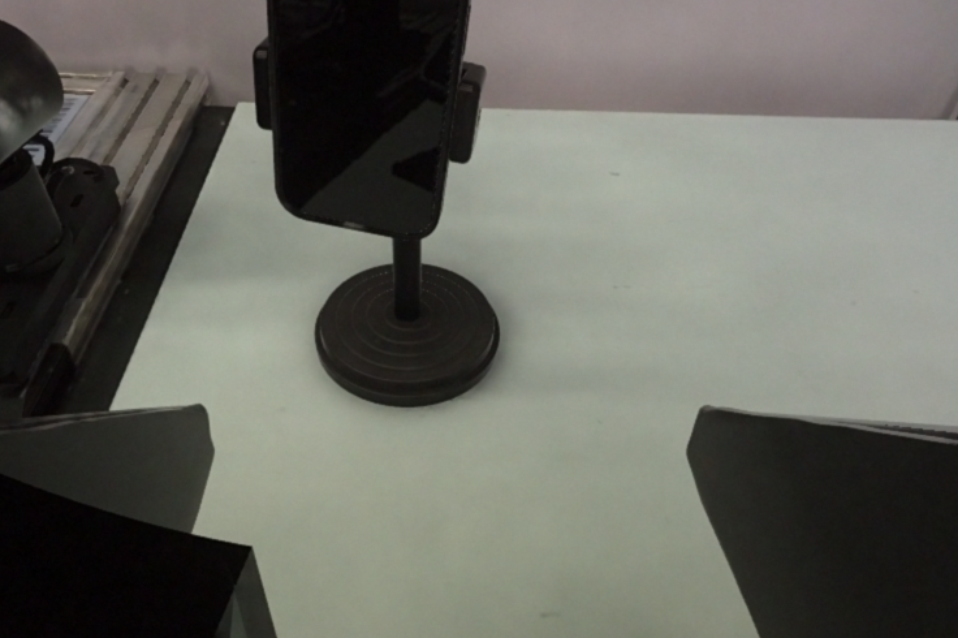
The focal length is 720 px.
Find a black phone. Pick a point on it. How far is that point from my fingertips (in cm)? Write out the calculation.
Where the fingertips would meet: pixel (451, 401), depth ≈ 12.4 cm
Black phone: pixel (341, 119), depth ≈ 29.7 cm
Forward = object depth - fingertip depth = 29.7 - 12.4 = 17.3 cm
Right of the fingertips ≈ -3.9 cm
Down from the fingertips ≈ -10.0 cm
Total distance = √(forward² + right² + down²) = √(17.3² + (-3.9)² + (-10.0)²) = 20.4 cm
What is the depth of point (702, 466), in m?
0.124
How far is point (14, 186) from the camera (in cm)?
41.1
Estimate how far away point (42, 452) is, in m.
0.075
